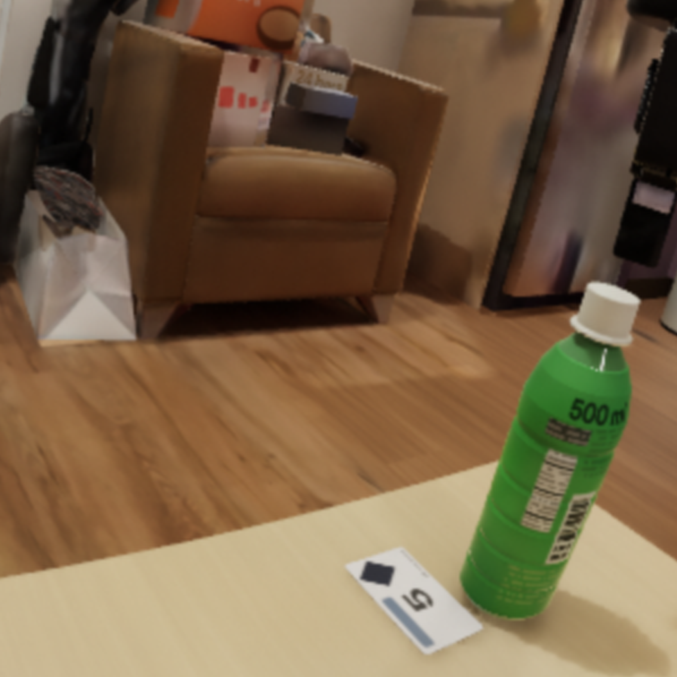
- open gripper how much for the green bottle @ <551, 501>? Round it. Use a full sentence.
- From the image, the width of the green bottle @ <551, 501> is estimated at 6 centimetres.
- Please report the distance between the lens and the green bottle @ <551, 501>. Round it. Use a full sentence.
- The depth of the green bottle @ <551, 501> is 39 centimetres.
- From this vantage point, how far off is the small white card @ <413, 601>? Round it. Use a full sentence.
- The small white card @ <413, 601> sits 42 centimetres from the camera.
